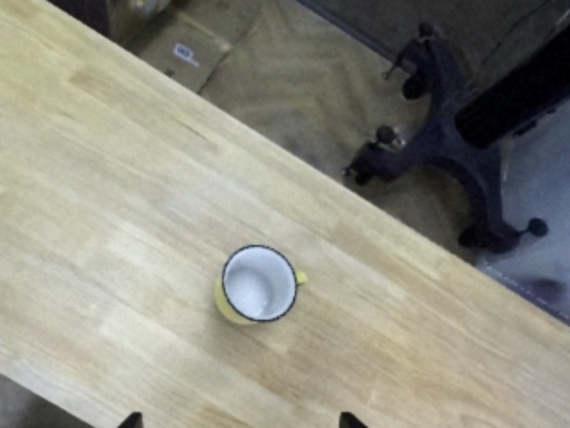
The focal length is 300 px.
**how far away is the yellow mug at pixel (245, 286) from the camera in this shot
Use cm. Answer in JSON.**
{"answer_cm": 42.5}

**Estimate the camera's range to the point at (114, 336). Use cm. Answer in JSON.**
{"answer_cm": 33.5}

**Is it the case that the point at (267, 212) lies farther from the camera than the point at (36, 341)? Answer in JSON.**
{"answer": true}

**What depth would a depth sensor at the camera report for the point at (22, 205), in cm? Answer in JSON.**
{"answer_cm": 35.9}

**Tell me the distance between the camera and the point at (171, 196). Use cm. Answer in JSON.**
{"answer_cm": 45.3}

